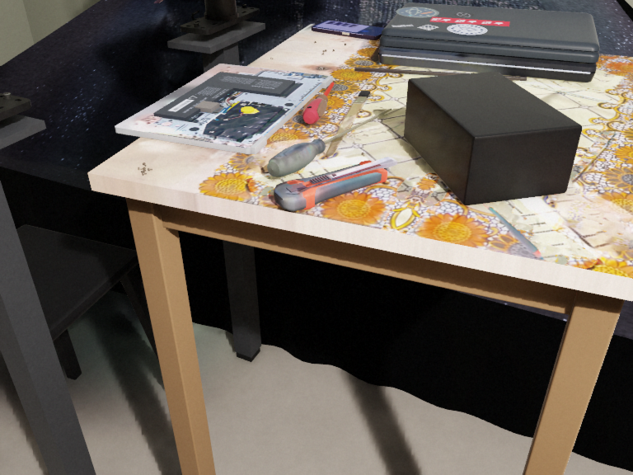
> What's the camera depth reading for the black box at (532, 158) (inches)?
25.9 inches, roughly.
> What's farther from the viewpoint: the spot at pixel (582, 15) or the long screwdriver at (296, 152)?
The spot at pixel (582, 15).
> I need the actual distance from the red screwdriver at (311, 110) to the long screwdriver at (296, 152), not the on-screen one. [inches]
About 6.0 inches, straight-line.
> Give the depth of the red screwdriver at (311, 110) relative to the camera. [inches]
Close to 33.8 inches.
